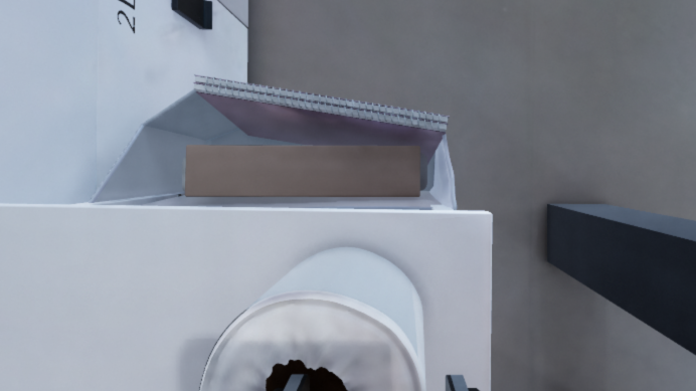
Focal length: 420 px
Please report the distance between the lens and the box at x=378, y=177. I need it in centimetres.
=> 49.2 cm
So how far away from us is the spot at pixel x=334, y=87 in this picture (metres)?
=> 1.031 m
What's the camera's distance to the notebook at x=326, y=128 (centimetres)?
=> 55.8 cm
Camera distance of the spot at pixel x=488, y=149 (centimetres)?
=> 99.9 cm
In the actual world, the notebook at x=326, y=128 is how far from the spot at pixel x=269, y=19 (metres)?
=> 0.614 m
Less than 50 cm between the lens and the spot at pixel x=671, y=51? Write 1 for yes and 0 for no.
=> 0
